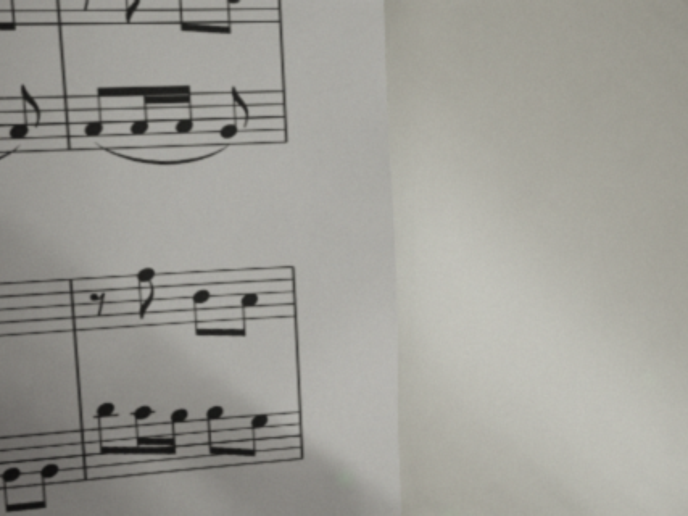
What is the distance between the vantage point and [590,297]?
0.427 feet

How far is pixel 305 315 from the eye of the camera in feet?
0.395

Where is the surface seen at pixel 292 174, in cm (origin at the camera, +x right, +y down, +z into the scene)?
(-0.7, -1.1, 11.9)

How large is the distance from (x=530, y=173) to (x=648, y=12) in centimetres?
3.0

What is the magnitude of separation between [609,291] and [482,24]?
0.146 feet

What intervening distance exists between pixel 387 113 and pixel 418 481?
0.179 ft

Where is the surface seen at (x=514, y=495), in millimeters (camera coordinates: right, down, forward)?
(26, 36, 131)

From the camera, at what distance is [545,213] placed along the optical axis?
12.8 cm

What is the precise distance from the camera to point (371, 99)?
120 mm

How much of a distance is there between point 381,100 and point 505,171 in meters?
0.022

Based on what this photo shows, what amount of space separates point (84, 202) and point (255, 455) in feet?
0.139

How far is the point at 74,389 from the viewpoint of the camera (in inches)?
4.63

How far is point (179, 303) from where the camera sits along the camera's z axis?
119mm

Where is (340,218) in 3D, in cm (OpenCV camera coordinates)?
(0.0, -0.6, 12.0)

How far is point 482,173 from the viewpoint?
0.126 m

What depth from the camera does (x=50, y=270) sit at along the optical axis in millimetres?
116

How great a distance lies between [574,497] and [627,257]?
0.038 metres

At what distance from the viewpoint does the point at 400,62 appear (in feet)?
0.400
